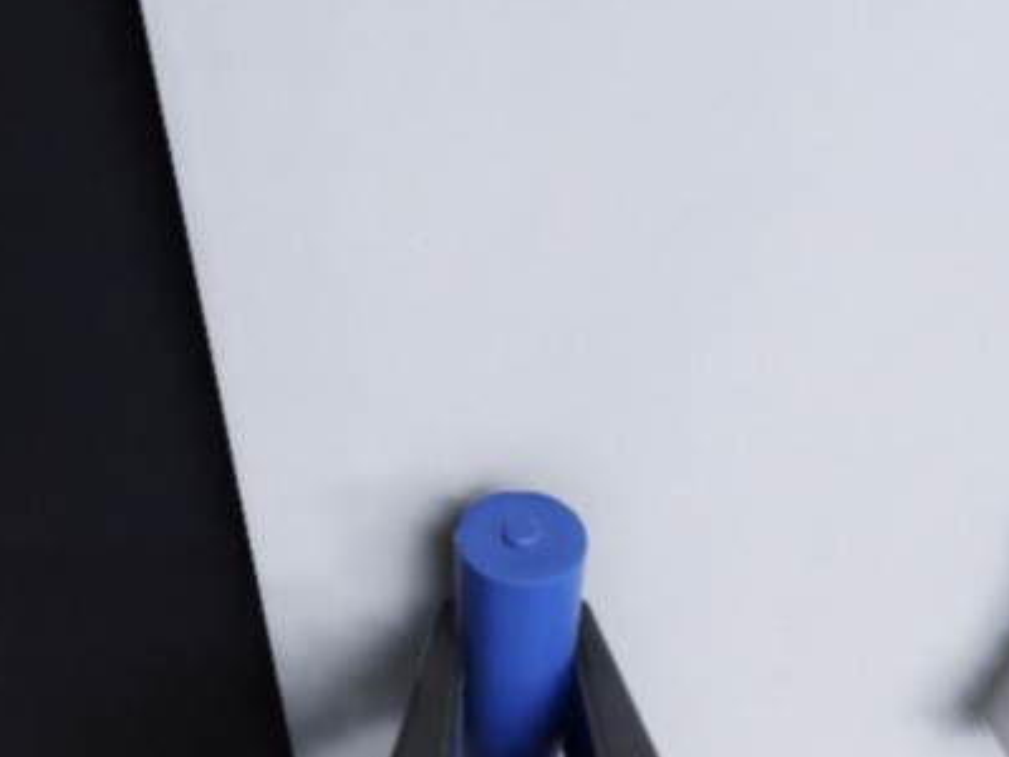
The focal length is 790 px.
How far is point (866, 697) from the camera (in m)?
0.125
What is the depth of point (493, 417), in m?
0.092
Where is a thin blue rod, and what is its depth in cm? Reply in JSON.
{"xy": [498, 586], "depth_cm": 8.3}
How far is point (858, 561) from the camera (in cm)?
10.7
